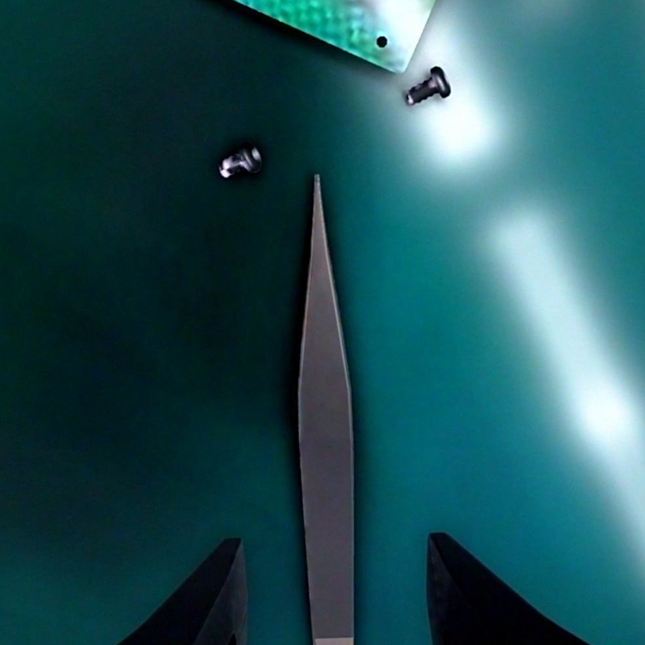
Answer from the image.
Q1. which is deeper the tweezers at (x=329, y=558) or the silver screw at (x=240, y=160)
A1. Looks like the tweezers.

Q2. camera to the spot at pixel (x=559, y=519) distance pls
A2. I'd say 0.14 metres.

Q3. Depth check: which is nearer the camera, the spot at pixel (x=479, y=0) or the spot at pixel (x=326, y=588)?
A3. Going with the spot at pixel (x=479, y=0).

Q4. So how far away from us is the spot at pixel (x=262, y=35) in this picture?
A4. Roughly 0.11 metres.

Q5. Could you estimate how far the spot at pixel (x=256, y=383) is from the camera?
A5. Close to 0.13 metres.

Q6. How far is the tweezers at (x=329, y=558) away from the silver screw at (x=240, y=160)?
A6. Estimated: 0.08 metres.

